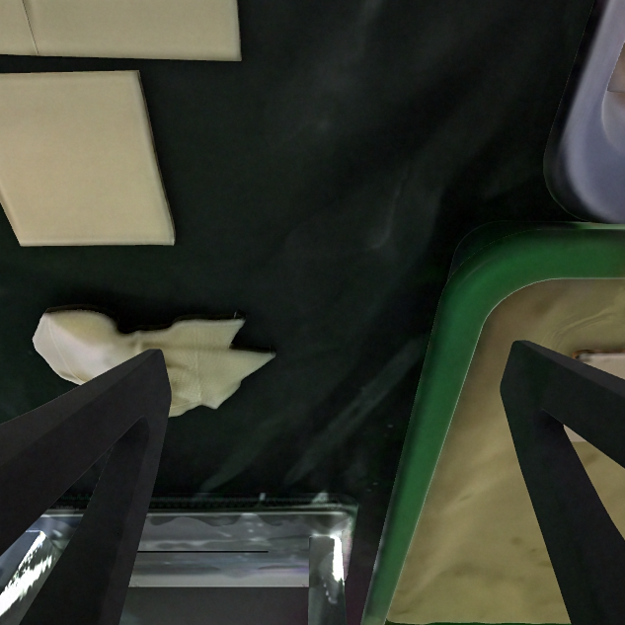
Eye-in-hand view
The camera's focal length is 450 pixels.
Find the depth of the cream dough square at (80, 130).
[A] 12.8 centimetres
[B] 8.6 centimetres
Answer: A
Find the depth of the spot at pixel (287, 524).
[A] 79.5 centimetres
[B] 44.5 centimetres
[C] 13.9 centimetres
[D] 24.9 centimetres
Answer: D
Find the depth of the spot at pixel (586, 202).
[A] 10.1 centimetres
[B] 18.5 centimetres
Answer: A
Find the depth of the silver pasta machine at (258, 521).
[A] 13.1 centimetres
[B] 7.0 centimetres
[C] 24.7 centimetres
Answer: C
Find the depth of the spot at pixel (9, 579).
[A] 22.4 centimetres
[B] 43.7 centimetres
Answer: A
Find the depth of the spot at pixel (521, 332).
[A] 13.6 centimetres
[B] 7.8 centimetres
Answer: A
